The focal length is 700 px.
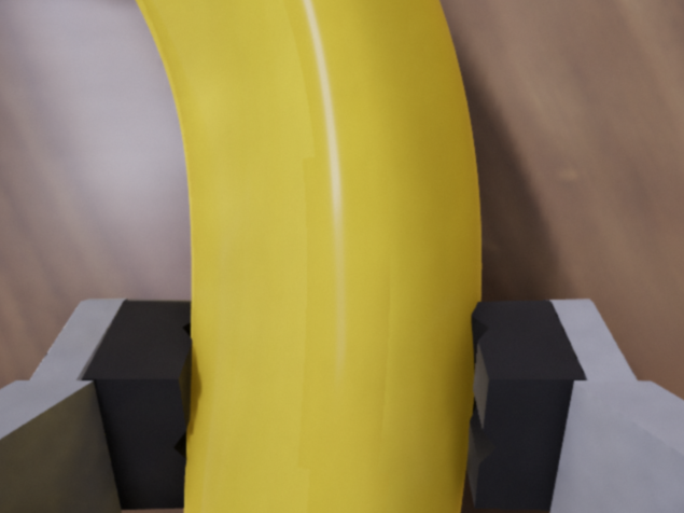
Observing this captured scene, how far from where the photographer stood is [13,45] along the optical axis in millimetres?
142

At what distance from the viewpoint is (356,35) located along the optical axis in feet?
0.225

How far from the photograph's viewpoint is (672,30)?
0.136 metres

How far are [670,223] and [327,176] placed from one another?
95mm

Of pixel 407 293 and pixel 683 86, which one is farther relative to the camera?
pixel 683 86

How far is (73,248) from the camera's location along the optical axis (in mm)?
141

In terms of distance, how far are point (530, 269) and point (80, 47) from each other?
0.328ft

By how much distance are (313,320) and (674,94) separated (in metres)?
0.104

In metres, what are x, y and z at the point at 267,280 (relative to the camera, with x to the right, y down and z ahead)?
(-0.007, 0.002, 0.069)

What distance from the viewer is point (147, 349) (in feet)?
0.239

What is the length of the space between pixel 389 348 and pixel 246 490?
1.9cm

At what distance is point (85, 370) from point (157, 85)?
85 mm

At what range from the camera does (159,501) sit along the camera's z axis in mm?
77

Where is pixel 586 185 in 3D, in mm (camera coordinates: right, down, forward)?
(48, -14, 137)

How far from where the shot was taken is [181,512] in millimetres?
140

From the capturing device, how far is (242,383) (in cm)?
6.9

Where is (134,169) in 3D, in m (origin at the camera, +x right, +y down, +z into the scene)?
(-0.041, -0.017, 0.141)

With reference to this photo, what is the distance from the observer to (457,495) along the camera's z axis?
7.7cm

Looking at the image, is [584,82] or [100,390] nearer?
[100,390]
